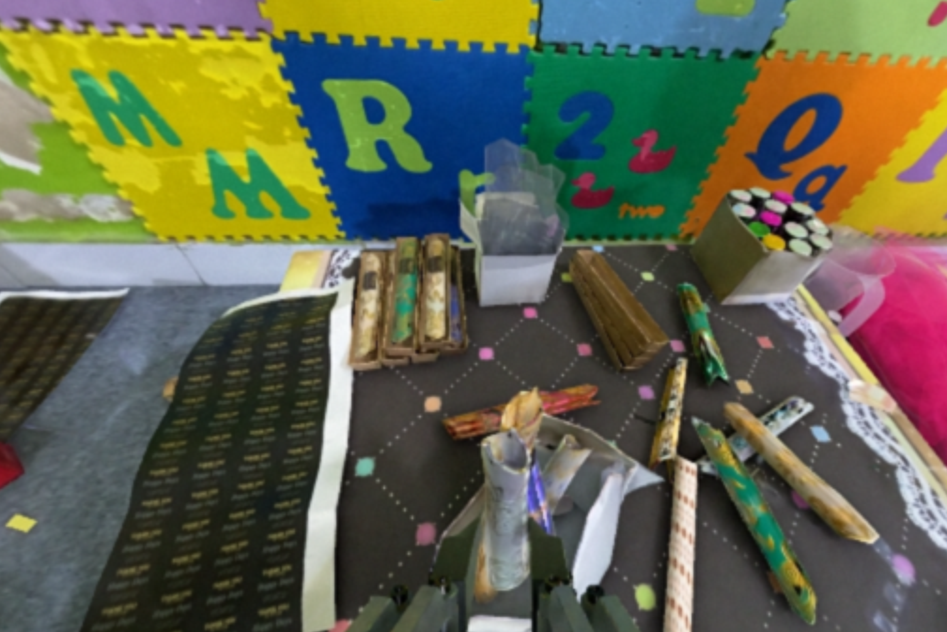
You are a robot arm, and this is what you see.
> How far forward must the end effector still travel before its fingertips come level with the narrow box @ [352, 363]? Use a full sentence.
Only counting the approach direction, the narrow box @ [352, 363] is forward of the fingertip plane by 5.6 inches.
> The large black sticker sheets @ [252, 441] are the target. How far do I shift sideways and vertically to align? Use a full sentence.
Centering the claw on the large black sticker sheets @ [252, 441] means moving it 7.7 inches left and 0.3 inches up.
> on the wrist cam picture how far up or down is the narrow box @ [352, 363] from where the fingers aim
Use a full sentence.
The up/down offset of the narrow box @ [352, 363] from the tool axis, in the tool frame, is 2.4 inches up.
